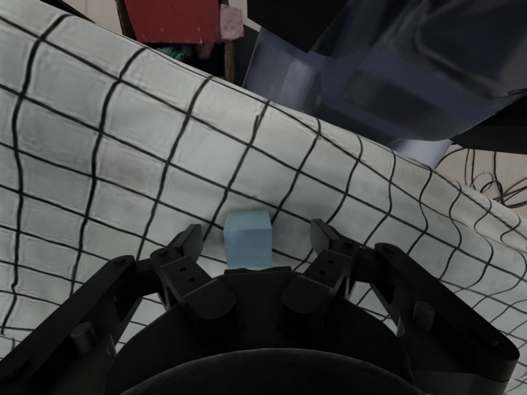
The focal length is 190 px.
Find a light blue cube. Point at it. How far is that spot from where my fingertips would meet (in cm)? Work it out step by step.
Where the fingertips would meet: pixel (256, 230), depth: about 15.3 cm
Light blue cube: pixel (257, 226), depth: about 13.6 cm
Ahead = object depth - fingertip depth = 13.6 - 15.3 = -1.7 cm
Right of the fingertips: about 0.1 cm
Down from the fingertips: about -0.5 cm
Distance = sqrt(ahead^2 + right^2 + down^2) = sqrt((-1.7)^2 + 0.1^2 + (-0.5)^2) = 1.8 cm
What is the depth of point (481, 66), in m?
0.24
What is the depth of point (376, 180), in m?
0.18
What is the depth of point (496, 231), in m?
0.24
